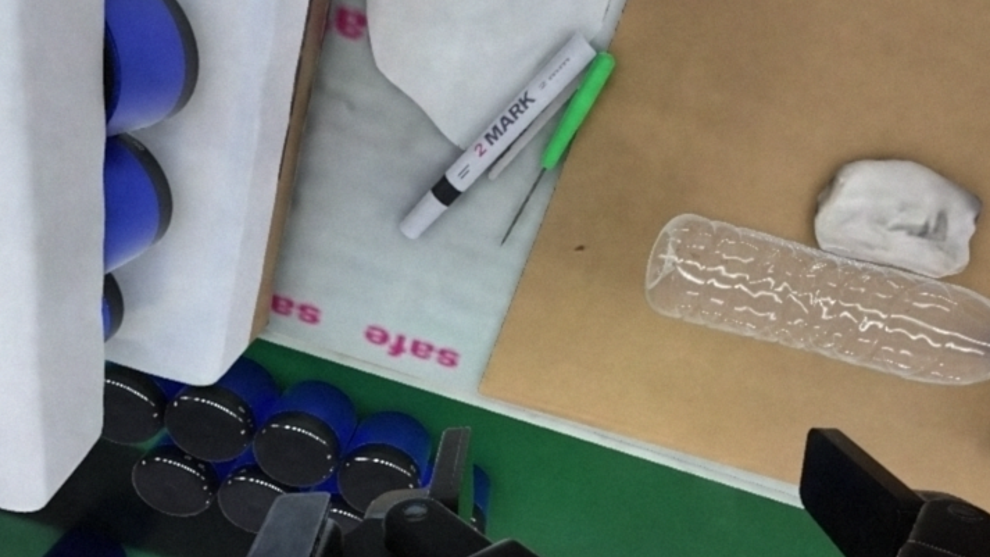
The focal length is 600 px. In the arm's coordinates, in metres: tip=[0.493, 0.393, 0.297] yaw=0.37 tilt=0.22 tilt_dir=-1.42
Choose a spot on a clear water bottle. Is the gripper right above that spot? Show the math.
Clear water bottle: pixel (758, 274)
Spot straight below the gripper: (586, 214)
Gap right in the picture ≈ 0.087 m
Gap up in the picture ≈ -0.014 m
Picture right, in the arm's axes = (cos(yaw), sin(yaw)) = (cos(0.37), sin(0.37)) = (0.932, 0.362)
Picture up, in the arm's axes = (-sin(yaw), cos(yaw)) = (-0.362, 0.932)
Move = gap right · picture right + gap up · picture up = 0.087 · (0.932, 0.362) + (-0.014) · (-0.362, 0.932) = (0.086, 0.018) m
New position = tip + move = (0.493, 0.393) + (0.086, 0.018) = (0.579, 0.411) m
Length of the move = √(0.086² + 0.018²) = 0.088 m
Lined up (within 0.02 m)? 0.088 ≥ 0.02, so no
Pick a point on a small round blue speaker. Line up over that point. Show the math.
Small round blue speaker: pixel (163, 65)
Spot straight below the gripper: (586, 214)
Gap right in the picture ≈ -0.158 m
Gap up in the picture ≈ 0.091 m
Picture right, in the arm's axes = (cos(yaw), sin(yaw)) = (cos(0.37), sin(0.37)) = (0.932, 0.362)
Picture up, in the arm's axes = (-sin(yaw), cos(yaw)) = (-0.362, 0.932)
Move = gap right · picture right + gap up · picture up = -0.158 · (0.932, 0.362) + 0.091 · (-0.362, 0.932) = (-0.180, 0.028) m
New position = tip + move = (0.493, 0.393) + (-0.180, 0.028) = (0.313, 0.421) m
Length of the move = √((-0.180)² + 0.028²) = 0.182 m
Lined up before the move (within 0.02 m)? 0.182 ≥ 0.02, so no
